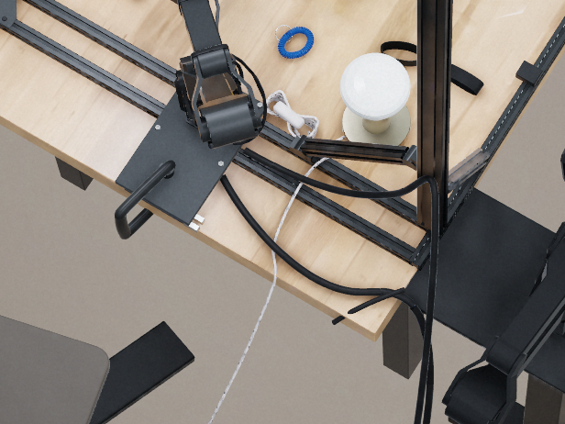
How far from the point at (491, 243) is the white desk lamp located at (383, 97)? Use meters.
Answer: 0.28
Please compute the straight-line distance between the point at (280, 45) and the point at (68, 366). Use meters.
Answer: 0.60
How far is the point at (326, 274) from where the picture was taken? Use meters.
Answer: 4.61
